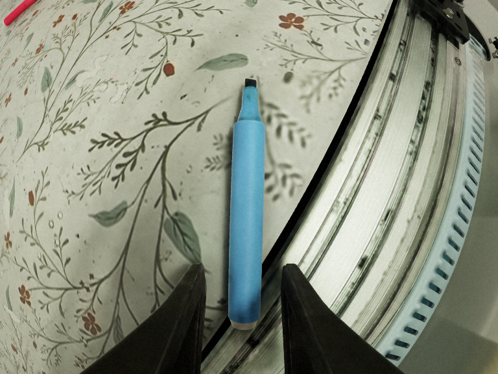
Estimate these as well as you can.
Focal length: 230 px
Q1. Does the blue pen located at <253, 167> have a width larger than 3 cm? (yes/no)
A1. No.

